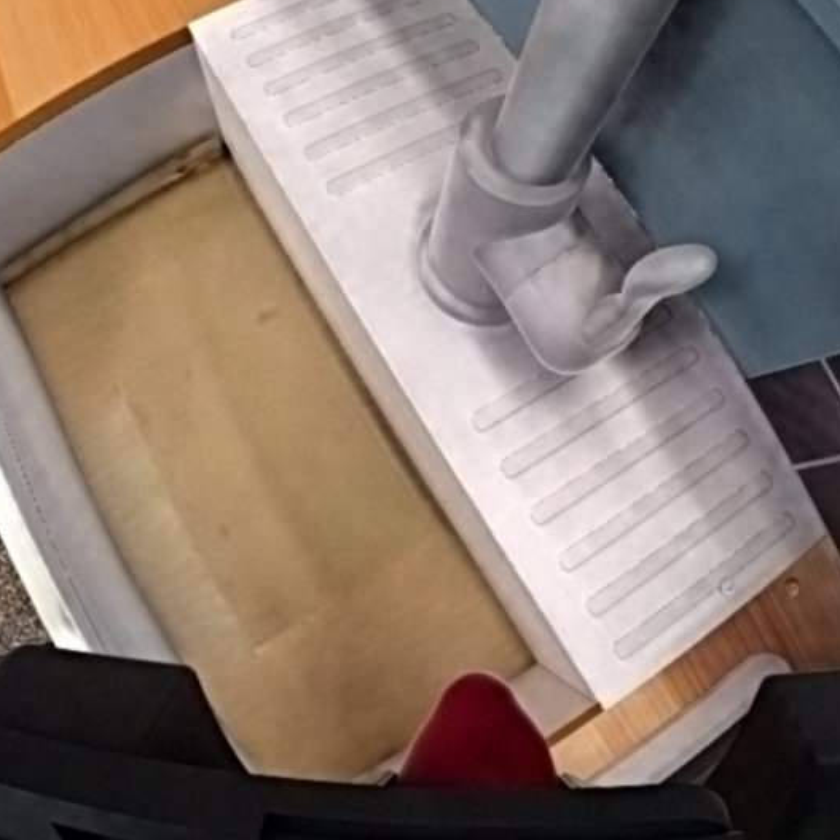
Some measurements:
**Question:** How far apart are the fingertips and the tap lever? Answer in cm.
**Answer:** 12.3cm.

